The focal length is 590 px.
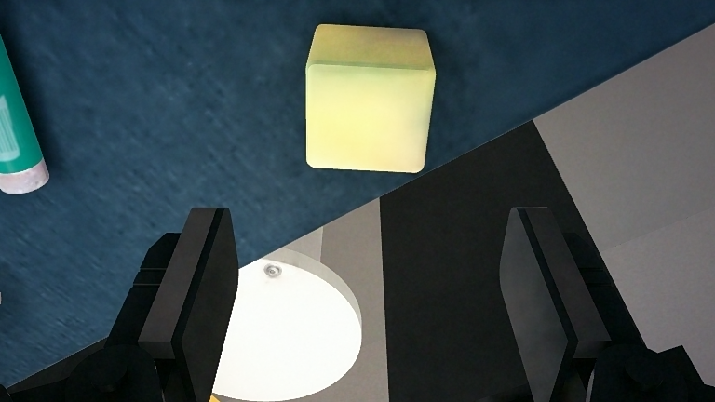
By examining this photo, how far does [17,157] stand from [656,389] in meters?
0.203

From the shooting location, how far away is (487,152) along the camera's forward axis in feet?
1.535

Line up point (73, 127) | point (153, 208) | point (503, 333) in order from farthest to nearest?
point (503, 333)
point (153, 208)
point (73, 127)

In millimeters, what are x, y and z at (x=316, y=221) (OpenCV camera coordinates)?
(-17, 8, 237)

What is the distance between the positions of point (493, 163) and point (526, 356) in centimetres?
35.5

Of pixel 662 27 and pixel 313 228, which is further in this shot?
pixel 313 228

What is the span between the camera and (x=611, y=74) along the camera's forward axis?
20.0cm

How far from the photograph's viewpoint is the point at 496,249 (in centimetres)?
38.3

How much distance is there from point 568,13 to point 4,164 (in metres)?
0.194

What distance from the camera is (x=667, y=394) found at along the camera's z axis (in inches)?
3.16

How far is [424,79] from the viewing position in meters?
0.162

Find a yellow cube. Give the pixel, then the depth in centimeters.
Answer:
(363, 118), 16.8 centimeters

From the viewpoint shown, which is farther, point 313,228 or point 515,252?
point 313,228

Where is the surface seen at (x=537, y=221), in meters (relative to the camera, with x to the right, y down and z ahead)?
(0.035, 0.004, 0.113)

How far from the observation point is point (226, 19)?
0.189 metres

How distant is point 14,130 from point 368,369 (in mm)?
1300

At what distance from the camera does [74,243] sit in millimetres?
244

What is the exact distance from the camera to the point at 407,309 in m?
0.387
